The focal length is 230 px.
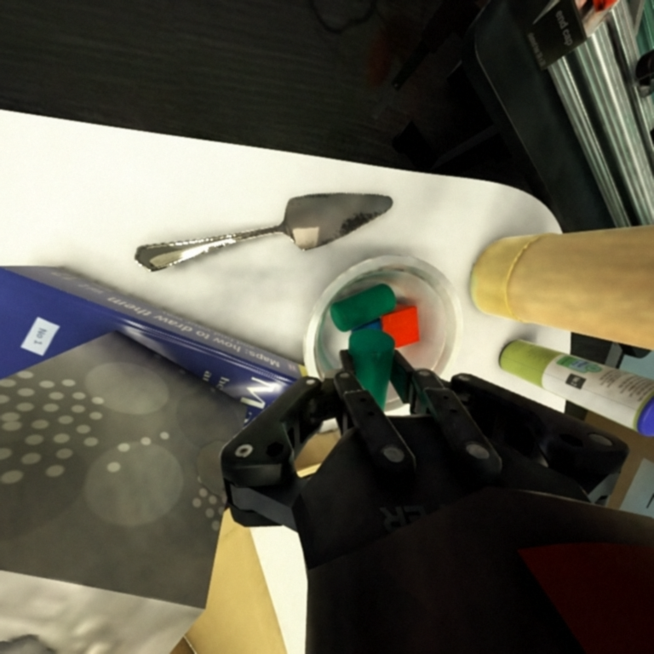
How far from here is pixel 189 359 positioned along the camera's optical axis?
183 mm

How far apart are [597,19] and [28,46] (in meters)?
1.274

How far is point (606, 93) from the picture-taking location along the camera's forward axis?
214 mm

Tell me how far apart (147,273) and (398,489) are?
239mm

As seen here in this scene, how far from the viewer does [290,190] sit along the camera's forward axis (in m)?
0.208

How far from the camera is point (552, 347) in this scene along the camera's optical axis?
347 mm

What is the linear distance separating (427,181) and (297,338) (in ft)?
0.694

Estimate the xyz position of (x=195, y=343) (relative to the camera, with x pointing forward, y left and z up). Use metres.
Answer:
(0.182, 0.104, -0.013)

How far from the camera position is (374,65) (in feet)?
2.794

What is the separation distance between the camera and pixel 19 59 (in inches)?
25.41

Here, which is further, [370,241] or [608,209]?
[608,209]

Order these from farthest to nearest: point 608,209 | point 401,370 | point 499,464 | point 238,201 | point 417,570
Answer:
point 608,209
point 238,201
point 401,370
point 499,464
point 417,570

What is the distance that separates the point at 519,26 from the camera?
20.9cm

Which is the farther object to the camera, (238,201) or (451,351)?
(451,351)

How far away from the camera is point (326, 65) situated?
817 mm

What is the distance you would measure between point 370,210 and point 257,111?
35.86 inches

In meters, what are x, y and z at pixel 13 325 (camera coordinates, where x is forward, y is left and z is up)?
(0.151, 0.207, 0.001)
